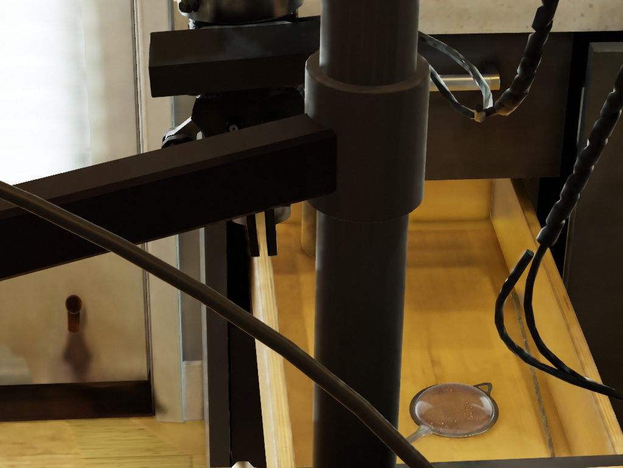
How far is pixel x=435, y=332 from me, looking through this camera?
Answer:
1.5 metres
Figure out whether pixel x=329, y=19 or the strainer located at x=469, y=404 is nearer the camera.
Answer:
Pixel x=329, y=19
distance camera pixel x=474, y=173
Answer:
1.6 metres
How far is pixel x=305, y=291 from pixel x=474, y=173?
Answer:
0.2 metres
How far apart, point to point, are pixel x=329, y=19 and the strainer located at x=469, y=404?
Answer:
0.9 metres
farther from camera: pixel x=390, y=380 or pixel x=134, y=23?
Answer:
Pixel x=134, y=23
